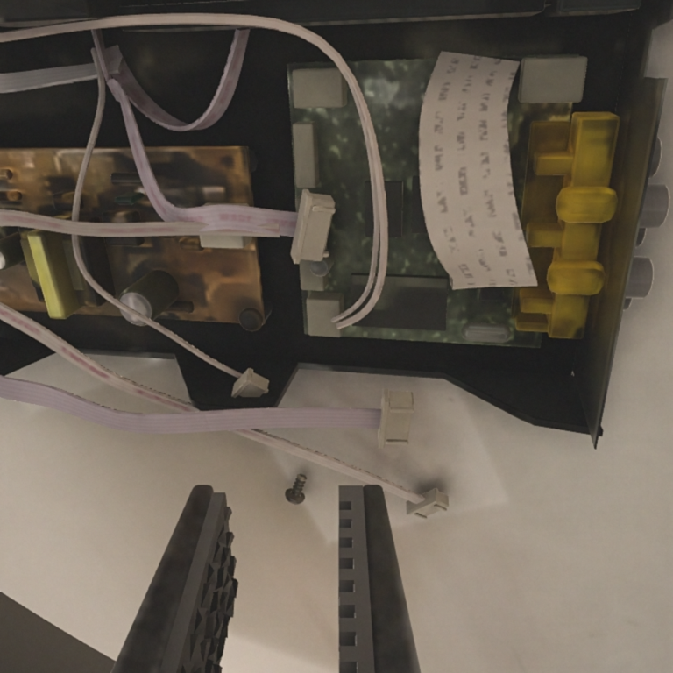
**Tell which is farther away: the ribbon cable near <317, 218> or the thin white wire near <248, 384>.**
thin white wire

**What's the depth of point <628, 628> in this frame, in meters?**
0.180

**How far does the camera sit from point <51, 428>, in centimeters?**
19.0

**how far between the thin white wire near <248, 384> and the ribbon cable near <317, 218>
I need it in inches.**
1.7

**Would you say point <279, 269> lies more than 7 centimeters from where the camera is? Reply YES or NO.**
YES

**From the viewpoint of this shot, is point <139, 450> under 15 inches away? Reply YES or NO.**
YES

